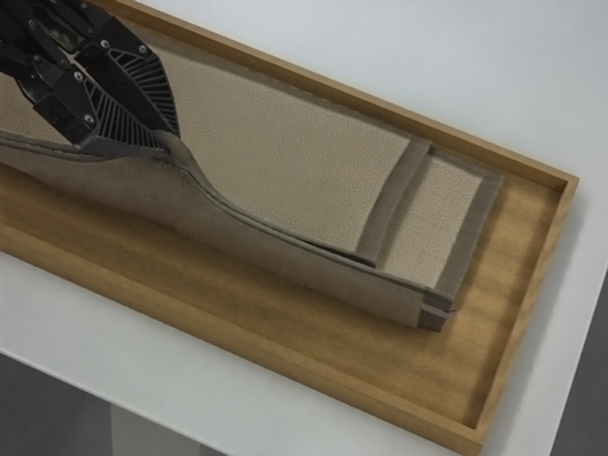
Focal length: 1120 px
Relative to the camera, the wooden tray wall near (553,174) sits at a depth of 90.3 cm.
As the crow flies, point (480,182) to the wooden tray wall near (553,174) is 6.0 cm.
As far as I can tell, point (518,184) is 91.5 cm from the camera.
Measured in 3D, the distance from point (602,109) to point (531,259) is 19.3 cm.
Looking at point (602,109) and point (282,358), the one further back is point (602,109).
Point (357,363) has a depth from the camera of 79.9 cm.
From the lens, point (371,79) is about 97.5 cm away.
